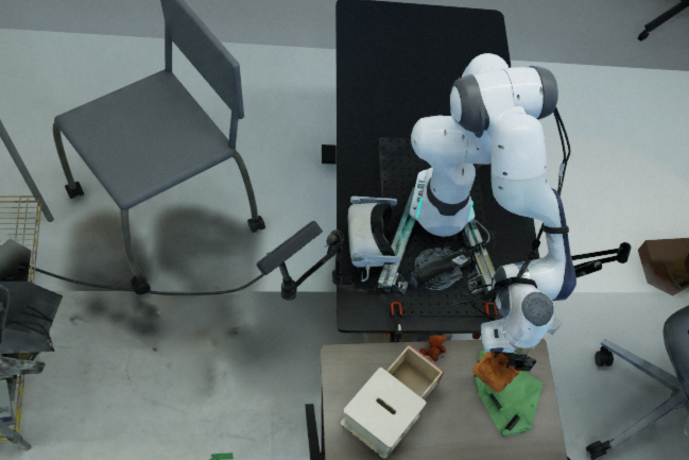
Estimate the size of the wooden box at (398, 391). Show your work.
Physical span ≈ 27.2 cm
Edges: (359, 440), (427, 356)
Apparent span = √((427 - 359)² + (440 - 356)²) = 108 px
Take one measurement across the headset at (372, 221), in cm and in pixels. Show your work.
Physical span ≈ 19.6 cm
Edges: (371, 197), (375, 266)
Apparent span = √((375 - 371)² + (266 - 197)²) = 69 px
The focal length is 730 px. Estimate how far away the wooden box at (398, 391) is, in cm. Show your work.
Distance = focal length × physical span / apparent span = 730 × 27.2 / 108 = 183.9 cm
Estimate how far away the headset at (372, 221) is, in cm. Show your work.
Distance = focal length × physical span / apparent span = 730 × 19.6 / 69 = 207.4 cm
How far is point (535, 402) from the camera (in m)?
1.975
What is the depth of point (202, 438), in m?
2.499
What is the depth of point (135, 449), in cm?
244.7
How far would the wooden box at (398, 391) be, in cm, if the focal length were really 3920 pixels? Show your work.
Distance = focal length × physical span / apparent span = 3920 × 27.2 / 108 = 987.3 cm
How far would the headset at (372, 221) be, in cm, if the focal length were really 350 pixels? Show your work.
Distance = focal length × physical span / apparent span = 350 × 19.6 / 69 = 99.4 cm
